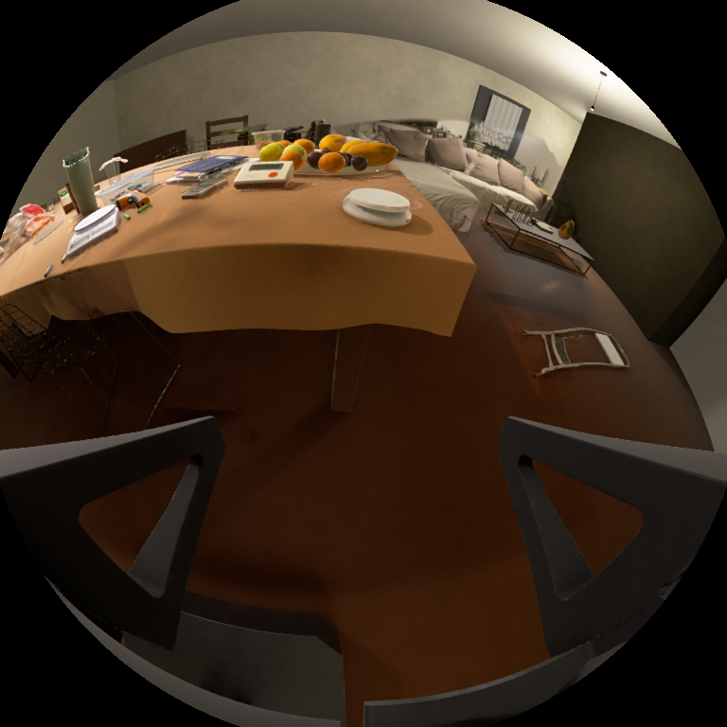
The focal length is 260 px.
what's the real distance the silver pocket scale @ (x=203, y=191) to the point at (x=286, y=277)
Answer:
368 millimetres.
what's the real distance the cream digital monitor @ (x=251, y=179) to the point at (x=444, y=310)
Answer:
504 millimetres.
what's the real distance the white kitchen scale @ (x=104, y=217) to the round white scale @ (x=384, y=211)
Answer:
653 millimetres.
what's the real distance the point at (x=197, y=426) to the point at (x=447, y=274)
Answer:
402 millimetres.
what's the real distance the point at (x=544, y=442) to the point at (x=247, y=252)
Answer:
391 millimetres.
Tell me the depth offset from the point at (x=544, y=442) to the white kitchen scale @ (x=104, y=217).
Answer:
277 millimetres.
Estimate depth: the point at (x=247, y=252).
Answer:
330 millimetres.
Guess how far the silver pocket scale @ (x=203, y=191) is from the lens.
Answer:
434 millimetres.
